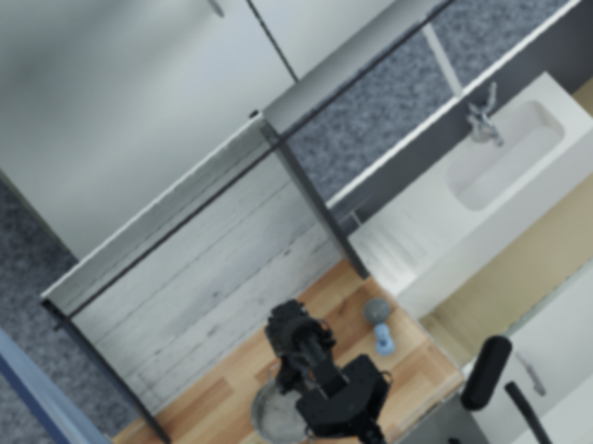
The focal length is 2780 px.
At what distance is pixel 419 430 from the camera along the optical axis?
3572mm

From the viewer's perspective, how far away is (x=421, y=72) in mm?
4332

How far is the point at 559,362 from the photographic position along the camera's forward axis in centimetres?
373.4

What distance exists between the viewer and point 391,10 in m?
3.32

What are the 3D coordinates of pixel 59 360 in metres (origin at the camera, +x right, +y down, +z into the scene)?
(-0.364, 0.213, 4.295)

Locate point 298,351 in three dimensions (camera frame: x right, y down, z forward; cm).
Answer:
(0.2, 15.4, 332.2)

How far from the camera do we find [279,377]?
11.385 ft

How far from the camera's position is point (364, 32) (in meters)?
3.31

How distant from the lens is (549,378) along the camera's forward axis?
12.306ft

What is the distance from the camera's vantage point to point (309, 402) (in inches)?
123.70

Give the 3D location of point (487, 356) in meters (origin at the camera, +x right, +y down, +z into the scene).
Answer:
(0.213, 0.151, 3.106)

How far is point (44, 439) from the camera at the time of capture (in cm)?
424.4
